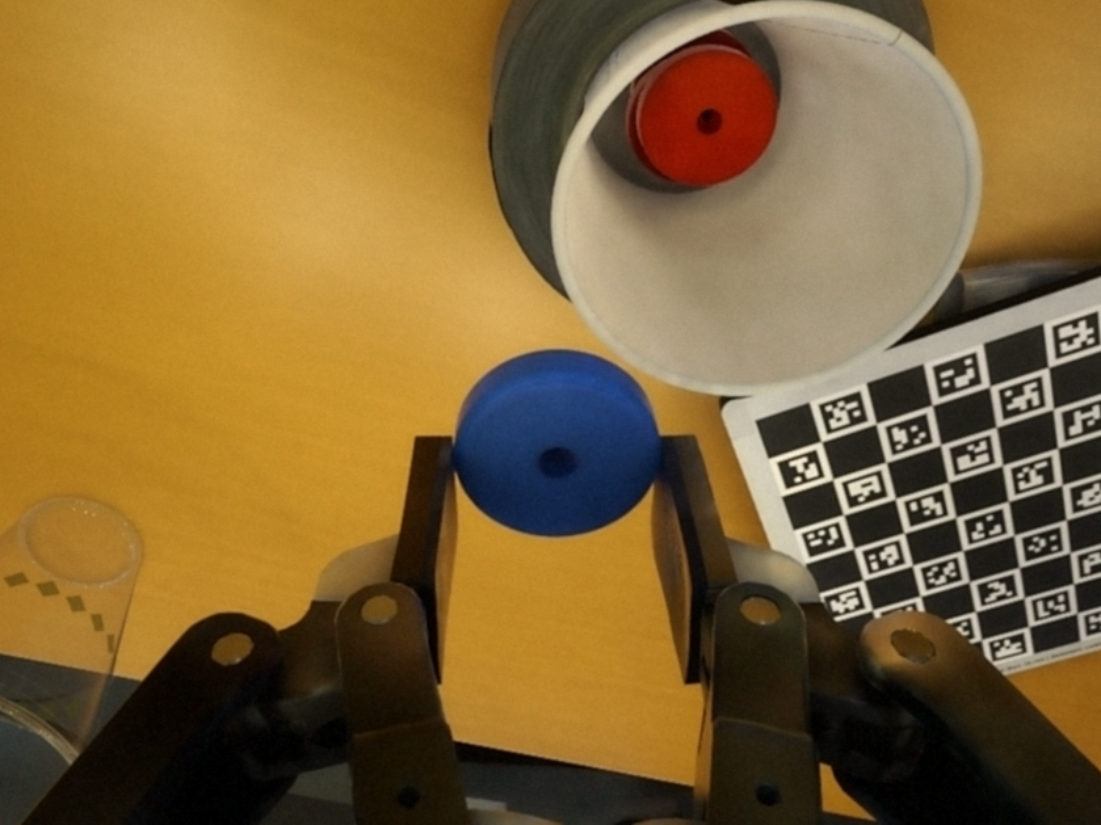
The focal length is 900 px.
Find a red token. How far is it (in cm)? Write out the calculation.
Location: (744, 84)
Edges: (655, 166), (757, 64)
Size in the image = √((757 - 655)² + (166 - 64)²) = 144 px
Physical size ≈ 3.7 cm
Depth = focal length · physical size / size in the image = 900 · 3.7 / 144 = 23.1 cm
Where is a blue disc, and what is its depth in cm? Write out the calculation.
Location: (554, 464)
Edges: (454, 443), (661, 443)
Size in the image = 661 - 454 = 207 px
Physical size ≈ 3.6 cm
Depth = focal length · physical size / size in the image = 900 · 3.6 / 207 = 15.7 cm
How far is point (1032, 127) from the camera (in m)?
0.293
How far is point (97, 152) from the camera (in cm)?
29.5
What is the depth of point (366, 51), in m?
0.280
